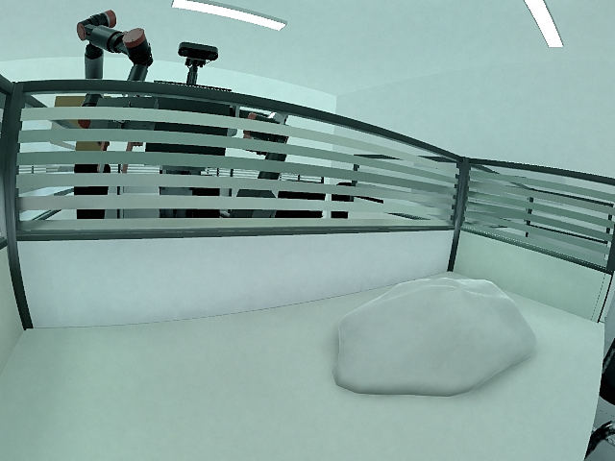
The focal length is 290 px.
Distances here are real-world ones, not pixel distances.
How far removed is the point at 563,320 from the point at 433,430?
501 millimetres

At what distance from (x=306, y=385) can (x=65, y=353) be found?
31.1cm

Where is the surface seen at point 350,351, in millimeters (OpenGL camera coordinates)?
(54, -152, -339)

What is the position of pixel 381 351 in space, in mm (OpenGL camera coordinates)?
(88, -144, -313)

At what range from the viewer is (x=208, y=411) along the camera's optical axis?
0.774 feet

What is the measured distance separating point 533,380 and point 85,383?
1.854 ft

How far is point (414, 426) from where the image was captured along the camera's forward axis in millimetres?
231

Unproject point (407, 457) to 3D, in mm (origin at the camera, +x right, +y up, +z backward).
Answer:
(90, -204, -192)

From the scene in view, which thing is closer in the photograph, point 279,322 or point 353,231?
point 279,322

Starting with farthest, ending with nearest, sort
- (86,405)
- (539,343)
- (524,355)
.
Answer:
(539,343), (524,355), (86,405)

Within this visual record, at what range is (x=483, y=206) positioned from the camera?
2.346 ft

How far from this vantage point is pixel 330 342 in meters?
0.397

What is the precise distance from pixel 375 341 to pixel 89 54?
1034 millimetres

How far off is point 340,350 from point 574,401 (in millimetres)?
343

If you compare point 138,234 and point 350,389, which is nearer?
point 350,389

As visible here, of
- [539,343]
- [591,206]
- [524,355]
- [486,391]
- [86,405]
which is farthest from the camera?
[591,206]

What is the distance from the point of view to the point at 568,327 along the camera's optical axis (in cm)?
40.9

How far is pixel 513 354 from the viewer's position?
29.9 cm

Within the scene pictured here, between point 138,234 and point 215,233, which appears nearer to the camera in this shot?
point 138,234

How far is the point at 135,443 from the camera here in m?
0.172

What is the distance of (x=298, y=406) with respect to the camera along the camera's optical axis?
26.1 cm

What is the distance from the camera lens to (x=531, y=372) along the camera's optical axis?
296mm

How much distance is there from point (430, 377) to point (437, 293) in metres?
0.154
